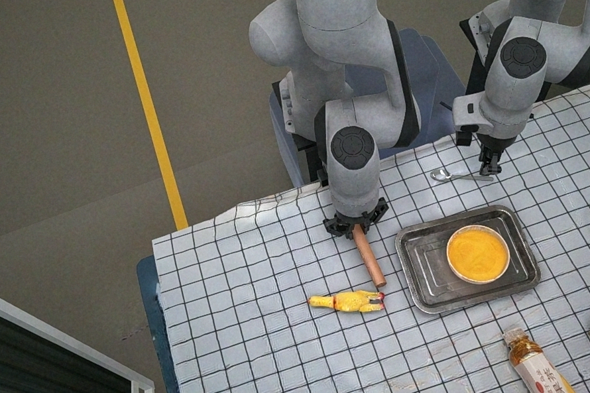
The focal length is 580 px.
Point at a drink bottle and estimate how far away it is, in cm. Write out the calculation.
Pixel: (531, 353)
Opposite edges: (523, 381), (550, 360)
Span in the image = √((550 − 523)² + (381 − 360)²) = 34 px
Actual span ≈ 5.9 cm
Depth = focal length × actual span / span in the image = 580 × 5.9 / 34 = 100.6 cm
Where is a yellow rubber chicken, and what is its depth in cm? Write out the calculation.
Pixel: (353, 304)
Opposite edges: (307, 301), (369, 301)
Span in the image = 369 − 307 = 62 px
Actual span ≈ 12.2 cm
Depth = focal length × actual span / span in the image = 580 × 12.2 / 62 = 114.1 cm
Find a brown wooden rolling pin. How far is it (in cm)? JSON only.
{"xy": [363, 242], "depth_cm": 118.1}
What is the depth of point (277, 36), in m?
1.003
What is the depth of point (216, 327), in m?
1.151
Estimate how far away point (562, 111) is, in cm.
131.2
